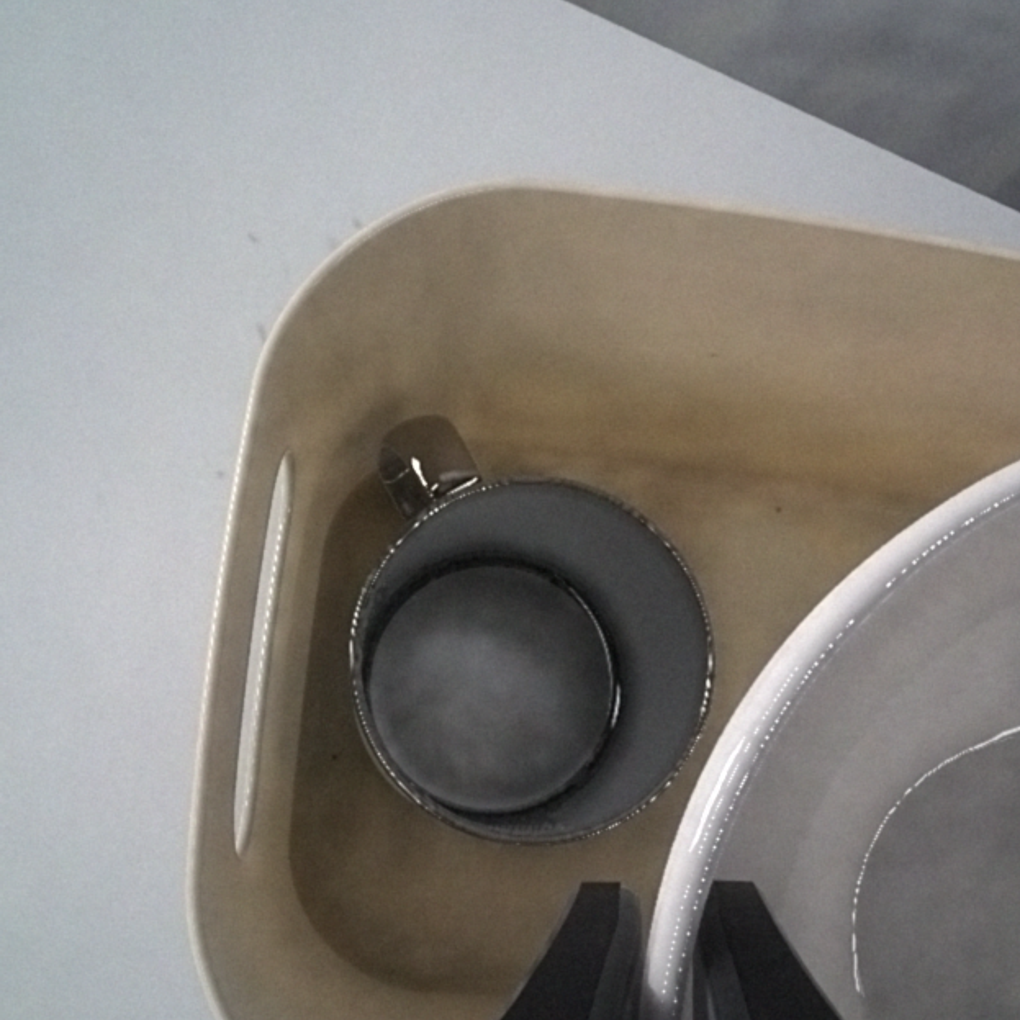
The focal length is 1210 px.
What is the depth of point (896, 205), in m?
0.415
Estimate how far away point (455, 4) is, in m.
0.390
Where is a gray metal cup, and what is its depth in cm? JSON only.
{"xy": [588, 711], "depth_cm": 34.8}
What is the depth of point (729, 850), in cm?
13.1
